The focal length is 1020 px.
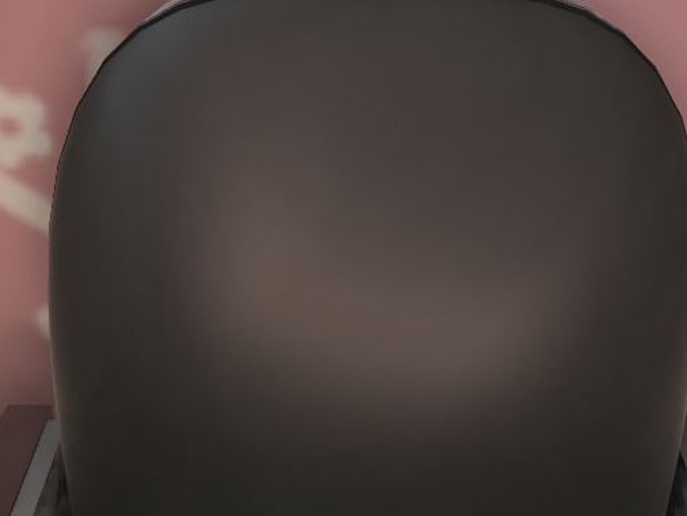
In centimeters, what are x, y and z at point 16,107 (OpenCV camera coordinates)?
(-3.4, -1.6, 10.7)

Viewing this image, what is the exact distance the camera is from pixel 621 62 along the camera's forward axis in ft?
0.245

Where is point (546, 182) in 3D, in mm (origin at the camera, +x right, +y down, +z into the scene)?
(15, -6, 75)

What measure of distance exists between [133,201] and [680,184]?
4.2 cm

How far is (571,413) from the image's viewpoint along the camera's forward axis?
0.265 ft

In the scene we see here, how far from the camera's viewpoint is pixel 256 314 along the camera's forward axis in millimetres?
78

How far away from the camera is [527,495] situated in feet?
0.274

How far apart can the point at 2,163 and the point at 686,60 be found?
0.073m

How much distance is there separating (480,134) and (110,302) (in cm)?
3.1

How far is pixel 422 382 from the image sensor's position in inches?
3.10

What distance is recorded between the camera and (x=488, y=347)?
0.256 feet

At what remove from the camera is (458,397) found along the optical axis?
0.260 feet

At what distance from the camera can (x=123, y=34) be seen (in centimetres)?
10.3

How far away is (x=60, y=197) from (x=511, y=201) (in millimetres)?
35

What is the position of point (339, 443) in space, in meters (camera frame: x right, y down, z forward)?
(0.000, 0.015, 0.081)

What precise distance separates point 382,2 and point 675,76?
4.5 cm

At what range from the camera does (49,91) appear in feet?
0.349
